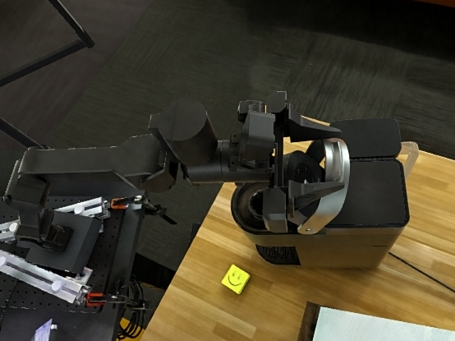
Q1. Determine whether the yellow whiteboard eraser is wider than 9 cm.
A1. no

Q2. depth of the yellow whiteboard eraser
A rough figure will do. Tell me briefly.
A2. The camera is 84 cm from the yellow whiteboard eraser.

Q3. How far is the yellow whiteboard eraser located at column 236, row 276 from the dark stand located at column 306, row 326? A rough figure will do. Tell me briefly.
A3. I get 27 cm.

